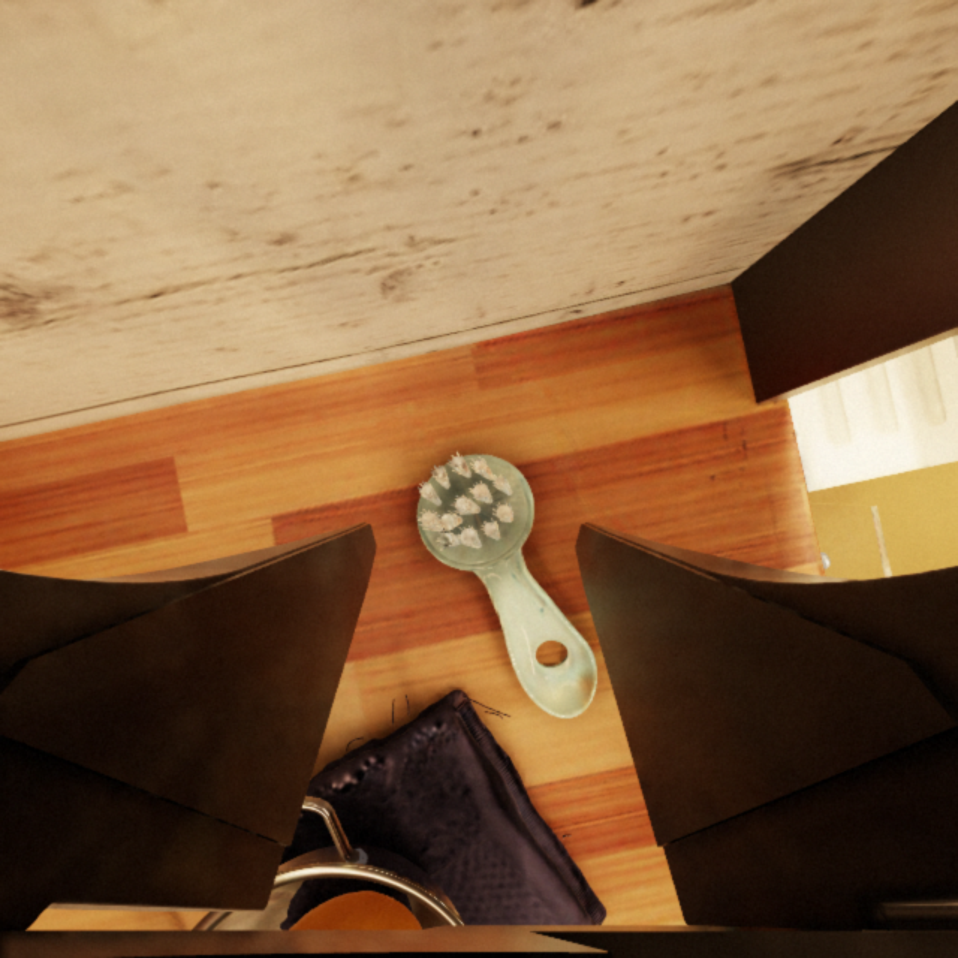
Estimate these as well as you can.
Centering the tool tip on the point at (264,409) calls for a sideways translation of 7.9 cm left.
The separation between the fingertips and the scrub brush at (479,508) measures 1.5 cm.
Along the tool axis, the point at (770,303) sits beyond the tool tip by 6.2 cm.
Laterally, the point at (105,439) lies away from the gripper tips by 13.8 cm left.
